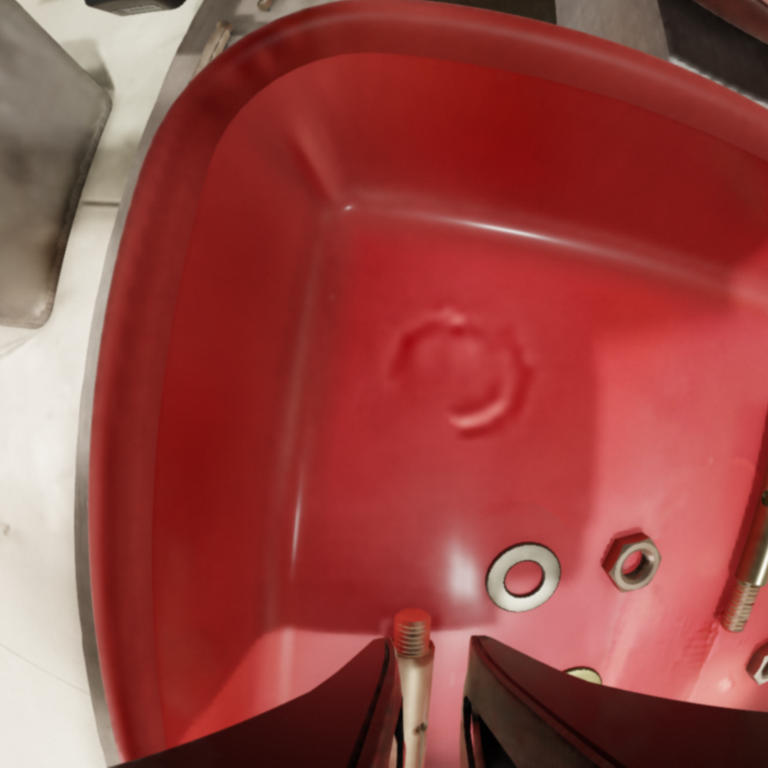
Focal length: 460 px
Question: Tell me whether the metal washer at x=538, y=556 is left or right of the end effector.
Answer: Right.

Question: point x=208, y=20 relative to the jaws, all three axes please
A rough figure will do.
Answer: Left by 0.11 metres, up by 0.26 metres, forward by 0.12 metres.

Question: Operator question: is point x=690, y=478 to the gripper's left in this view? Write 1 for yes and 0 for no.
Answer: 0

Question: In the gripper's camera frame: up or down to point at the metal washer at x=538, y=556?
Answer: Up.

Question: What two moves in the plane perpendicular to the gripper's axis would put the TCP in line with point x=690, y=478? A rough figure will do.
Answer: Right by 0.06 metres, up by 0.03 metres.

